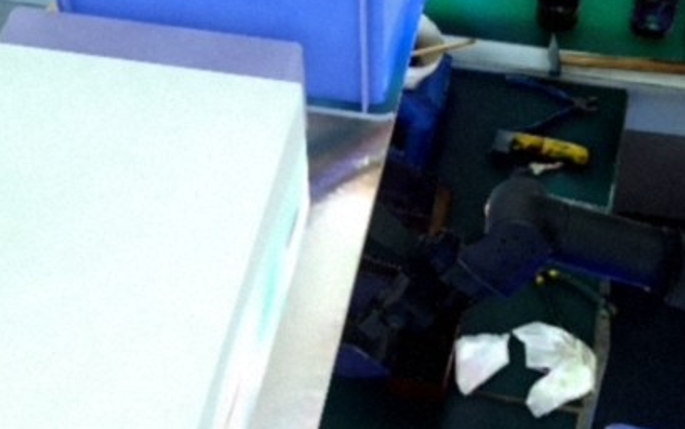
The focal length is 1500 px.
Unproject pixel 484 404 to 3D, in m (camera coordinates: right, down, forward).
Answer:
(0.193, 0.257, 2.027)

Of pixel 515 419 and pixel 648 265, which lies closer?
pixel 648 265

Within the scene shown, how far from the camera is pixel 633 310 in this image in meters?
2.69

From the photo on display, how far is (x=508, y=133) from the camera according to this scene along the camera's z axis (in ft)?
7.63

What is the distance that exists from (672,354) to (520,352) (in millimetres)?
643

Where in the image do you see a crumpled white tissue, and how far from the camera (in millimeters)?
(575,372), 2041 millimeters

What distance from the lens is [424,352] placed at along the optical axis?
6.807 ft

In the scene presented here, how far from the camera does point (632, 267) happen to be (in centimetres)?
176.4

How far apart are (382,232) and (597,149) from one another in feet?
1.98

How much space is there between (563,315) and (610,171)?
290 millimetres

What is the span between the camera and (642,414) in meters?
2.55

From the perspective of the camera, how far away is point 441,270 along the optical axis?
74.62 inches

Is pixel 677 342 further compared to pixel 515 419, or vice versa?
pixel 677 342

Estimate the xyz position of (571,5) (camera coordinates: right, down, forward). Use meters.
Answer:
(0.382, -0.346, 2.500)

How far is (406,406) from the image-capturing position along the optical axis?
202.9 centimetres

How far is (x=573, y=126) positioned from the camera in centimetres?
236.2

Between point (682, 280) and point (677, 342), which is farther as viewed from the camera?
point (677, 342)

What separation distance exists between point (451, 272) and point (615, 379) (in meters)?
0.88
